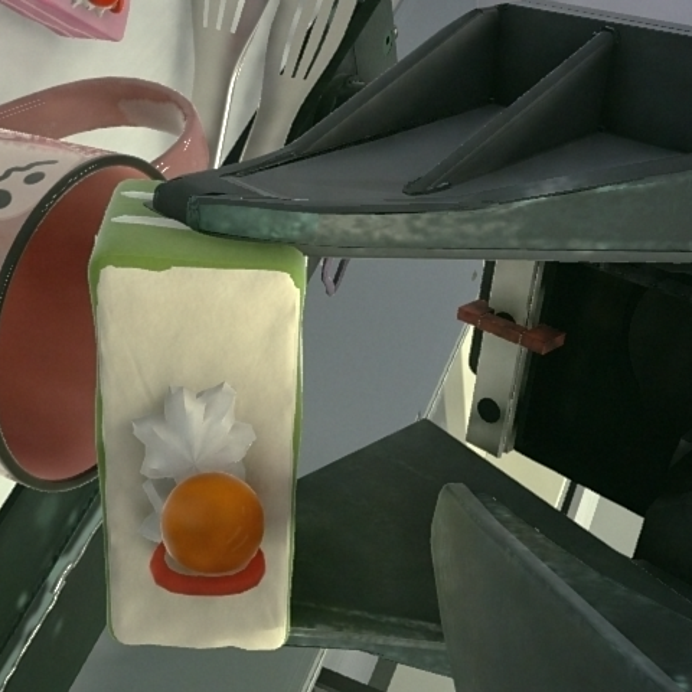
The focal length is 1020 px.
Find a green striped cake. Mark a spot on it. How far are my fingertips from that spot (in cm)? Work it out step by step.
Where the fingertips would meet: at (186, 465), depth ~ 14.1 cm
Green striped cake: at (208, 368), depth ~ 13.4 cm
Ahead = object depth - fingertip depth = 13.4 - 14.1 = -0.7 cm
Right of the fingertips ~ 0.3 cm
Down from the fingertips ~ -1.4 cm
Straight-line distance = sqrt(ahead**2 + right**2 + down**2) = sqrt((-0.7)**2 + 0.3**2 + (-1.4)**2) = 1.6 cm
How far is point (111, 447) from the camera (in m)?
0.140
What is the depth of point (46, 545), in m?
0.499
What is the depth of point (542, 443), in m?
0.219
